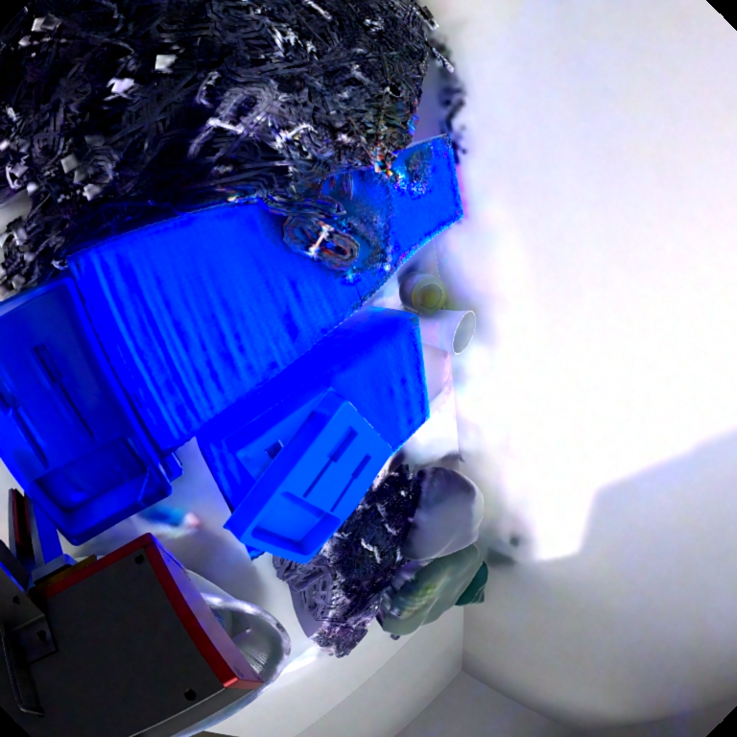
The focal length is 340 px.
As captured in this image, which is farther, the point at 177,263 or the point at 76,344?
the point at 177,263

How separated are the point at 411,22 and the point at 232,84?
20.7 cm

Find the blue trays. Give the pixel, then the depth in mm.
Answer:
[348,461], 287 mm

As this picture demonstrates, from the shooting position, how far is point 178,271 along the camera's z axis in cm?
19.3

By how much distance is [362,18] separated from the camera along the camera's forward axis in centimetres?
18.5

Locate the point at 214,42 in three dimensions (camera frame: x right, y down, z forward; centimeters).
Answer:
(-9.3, -19.7, 12.6)

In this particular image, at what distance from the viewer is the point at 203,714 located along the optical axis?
75mm

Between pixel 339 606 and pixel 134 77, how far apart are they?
71.6 cm

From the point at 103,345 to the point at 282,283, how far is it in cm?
13.8

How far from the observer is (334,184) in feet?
0.84

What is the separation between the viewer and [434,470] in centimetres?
60.0

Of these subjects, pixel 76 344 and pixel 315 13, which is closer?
pixel 76 344

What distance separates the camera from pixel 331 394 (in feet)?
0.91

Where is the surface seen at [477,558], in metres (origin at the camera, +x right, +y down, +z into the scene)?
(0.285, 0.496, 0.778)

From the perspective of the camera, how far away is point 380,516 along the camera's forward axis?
547 mm

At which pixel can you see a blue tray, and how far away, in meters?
(261, 439), 0.247 meters

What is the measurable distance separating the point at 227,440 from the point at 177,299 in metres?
0.11

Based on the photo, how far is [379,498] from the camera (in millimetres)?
543

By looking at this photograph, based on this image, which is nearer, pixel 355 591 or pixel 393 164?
pixel 393 164
